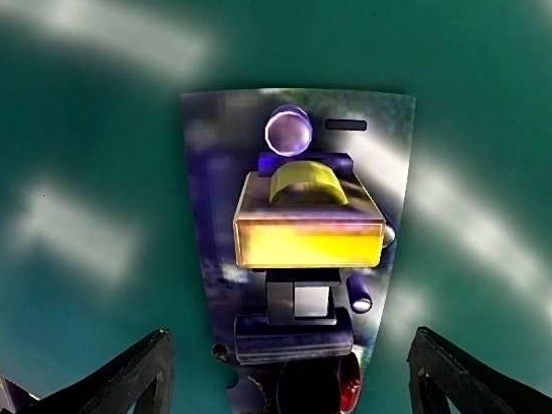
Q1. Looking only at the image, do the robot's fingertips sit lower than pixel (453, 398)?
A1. No.

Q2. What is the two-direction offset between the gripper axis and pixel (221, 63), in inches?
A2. Move the gripper 0.7 inches to the left and 3.2 inches up.

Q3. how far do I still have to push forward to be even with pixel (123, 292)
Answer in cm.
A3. 1.9 centimetres ahead.

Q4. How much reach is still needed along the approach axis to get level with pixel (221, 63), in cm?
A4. Pixel (221, 63) is 1.8 centimetres ahead.

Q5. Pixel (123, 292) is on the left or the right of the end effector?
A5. Left for pixel (123, 292).

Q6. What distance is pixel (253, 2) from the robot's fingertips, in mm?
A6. Roughly 101 millimetres.

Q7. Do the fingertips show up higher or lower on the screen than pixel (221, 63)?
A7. The fingertips are lower in the image.

